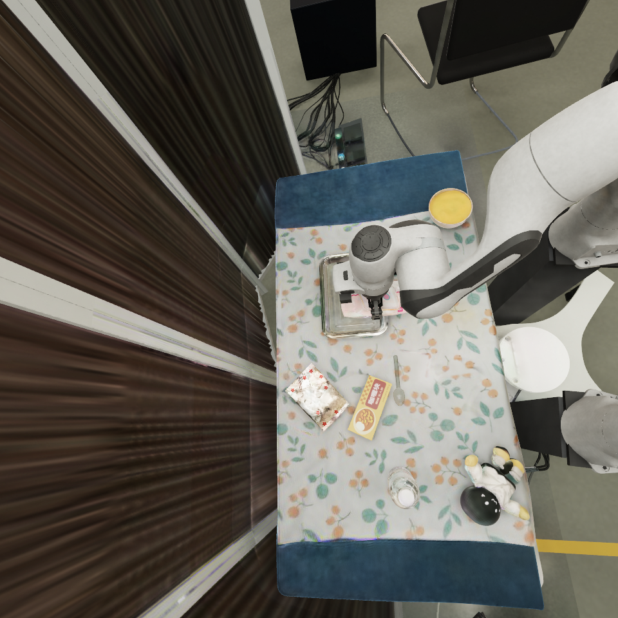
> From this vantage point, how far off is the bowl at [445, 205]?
103.1 centimetres
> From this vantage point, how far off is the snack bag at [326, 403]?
95.3 centimetres
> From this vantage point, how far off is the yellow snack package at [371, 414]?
93.3 centimetres
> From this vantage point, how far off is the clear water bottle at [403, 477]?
74.7 centimetres
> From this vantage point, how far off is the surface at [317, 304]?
106.9 centimetres
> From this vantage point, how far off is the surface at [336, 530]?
88.8 centimetres
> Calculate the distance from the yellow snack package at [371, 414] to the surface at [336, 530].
28.6 centimetres
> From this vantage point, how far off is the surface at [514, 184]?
47.5 centimetres
